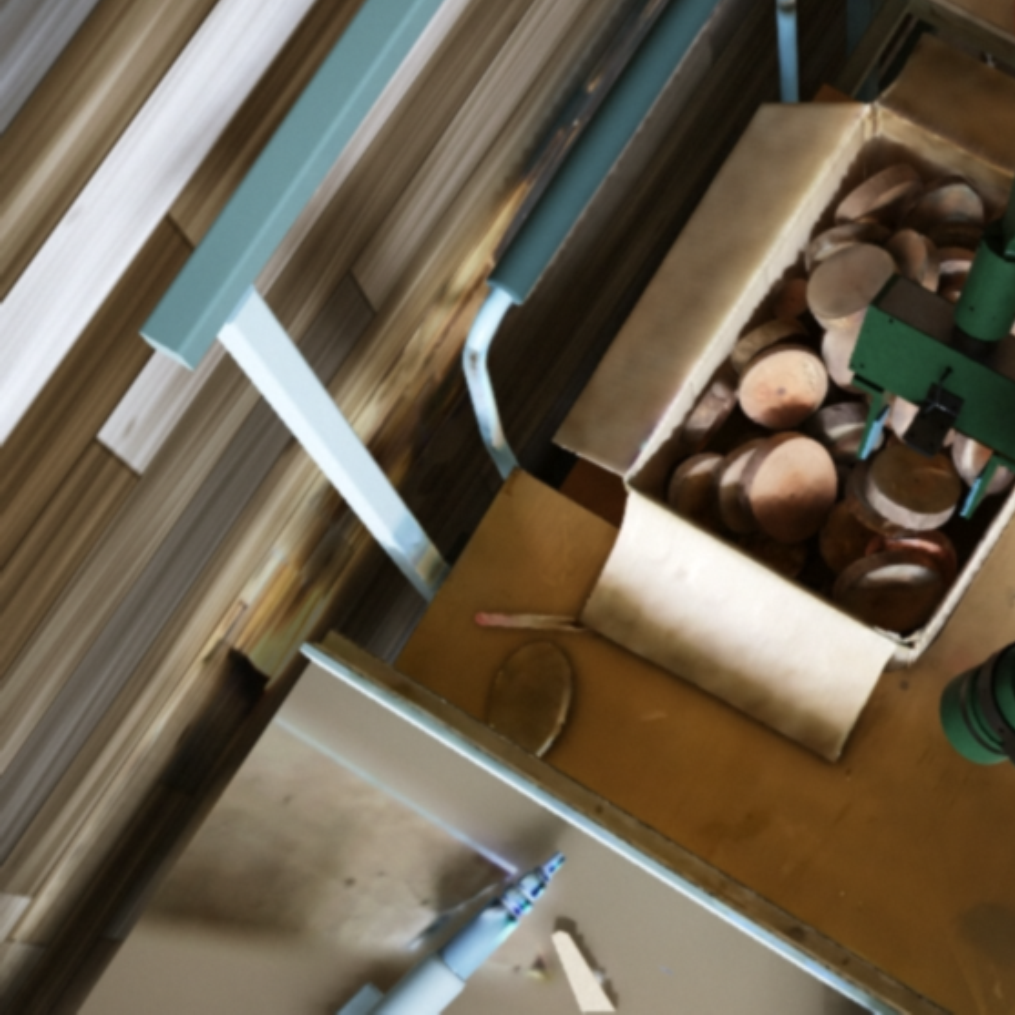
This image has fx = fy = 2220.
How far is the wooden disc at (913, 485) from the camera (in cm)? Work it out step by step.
Real size ~ 7.2 cm
Opposite edges: (869, 468), (956, 503)
Size in pixels = sqrt((956 - 869)**2 + (503 - 468)**2) = 94 px
Distance = focal length * real size / size in pixels = 2220 * 7.2 / 94 = 170.0 cm
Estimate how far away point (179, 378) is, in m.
1.39
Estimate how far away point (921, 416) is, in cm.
161.5
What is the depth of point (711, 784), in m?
1.73
